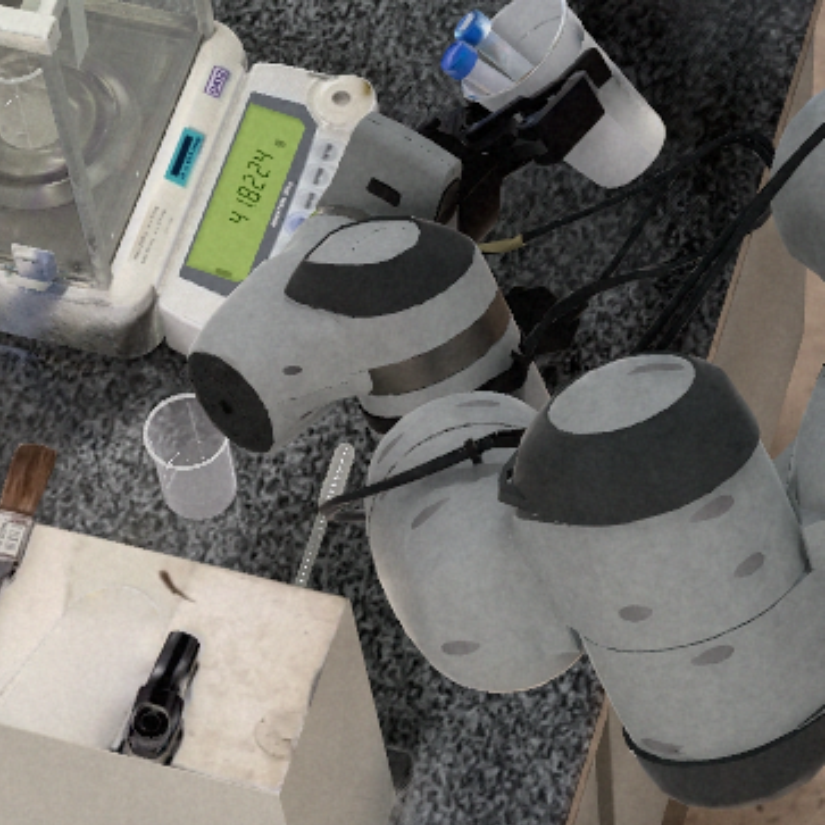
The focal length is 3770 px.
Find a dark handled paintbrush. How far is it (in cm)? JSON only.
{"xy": [3, 532], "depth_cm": 201.7}
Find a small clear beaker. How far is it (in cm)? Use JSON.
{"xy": [189, 471], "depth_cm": 223.3}
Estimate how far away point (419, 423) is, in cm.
183.3
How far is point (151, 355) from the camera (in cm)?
235.1
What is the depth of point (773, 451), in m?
3.33
